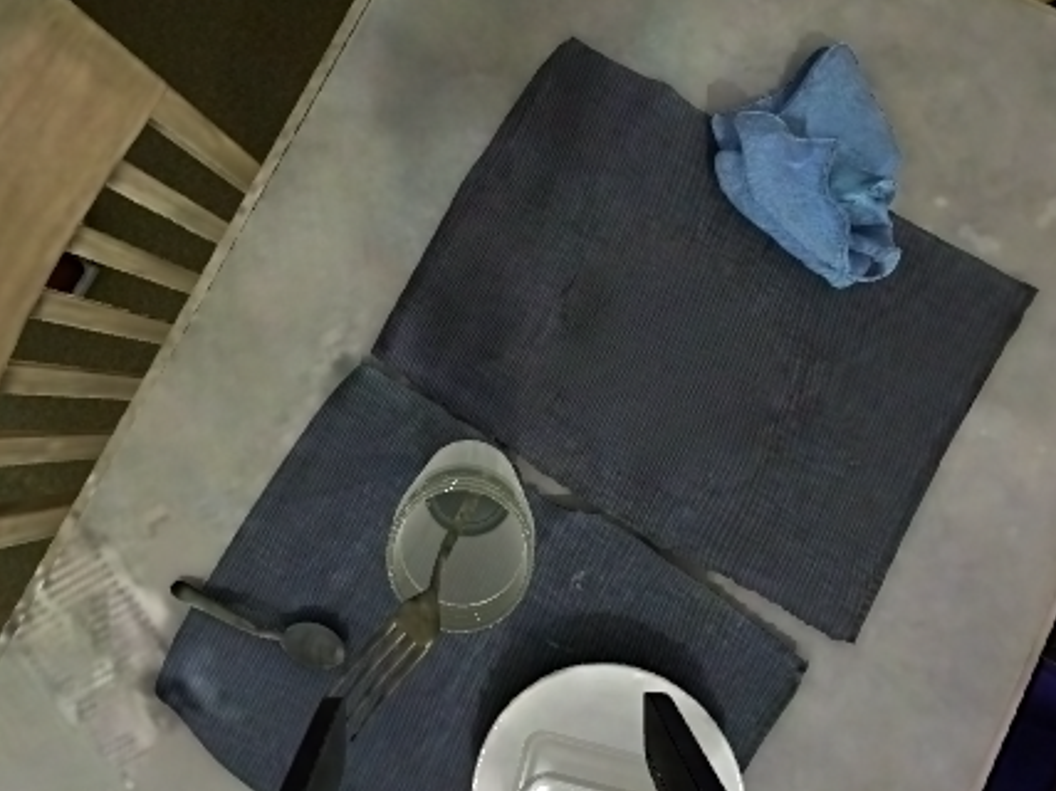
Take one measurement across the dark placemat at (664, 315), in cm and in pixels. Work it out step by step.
Physical span ≈ 45.3 cm
Edges: (453, 198), (937, 466)
Span in pixels = √((937 − 453)² + (466 − 198)²) = 553 px
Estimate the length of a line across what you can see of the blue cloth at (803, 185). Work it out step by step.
Physical span ≈ 12.8 cm
Edges: (742, 215), (895, 141)
Span in pixels = √((895 − 742)² + (215 − 141)²) = 170 px
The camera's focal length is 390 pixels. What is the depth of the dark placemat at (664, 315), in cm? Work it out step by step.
Depth = focal length × physical span ÷ span in pixels = 390 × 45.3 ÷ 553 = 31.9 cm
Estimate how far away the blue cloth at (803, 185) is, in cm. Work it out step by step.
Depth = focal length × physical span ÷ span in pixels = 390 × 12.8 ÷ 170 = 29.4 cm
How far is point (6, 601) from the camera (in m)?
1.07
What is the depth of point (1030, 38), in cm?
33.5
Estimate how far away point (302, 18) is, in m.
1.16
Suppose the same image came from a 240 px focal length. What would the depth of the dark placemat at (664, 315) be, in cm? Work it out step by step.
Depth = focal length × physical span ÷ span in pixels = 240 × 45.3 ÷ 553 = 19.7 cm
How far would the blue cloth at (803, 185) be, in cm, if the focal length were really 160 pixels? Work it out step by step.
Depth = focal length × physical span ÷ span in pixels = 160 × 12.8 ÷ 170 = 12.0 cm
